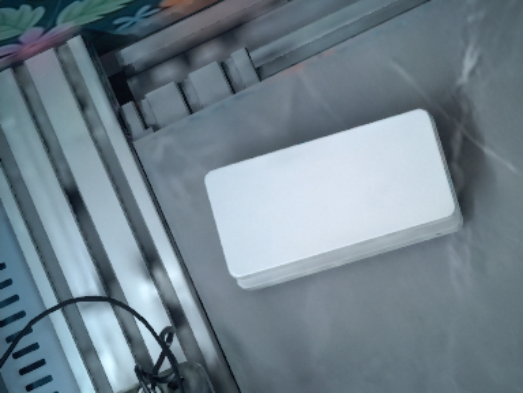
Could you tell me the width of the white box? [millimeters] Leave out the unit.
79

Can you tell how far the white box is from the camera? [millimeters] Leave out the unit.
1189

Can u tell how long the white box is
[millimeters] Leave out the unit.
140

